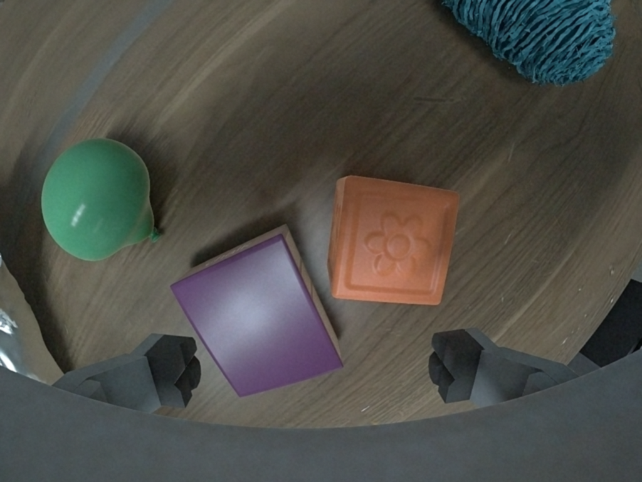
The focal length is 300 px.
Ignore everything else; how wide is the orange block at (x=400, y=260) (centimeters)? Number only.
6.1
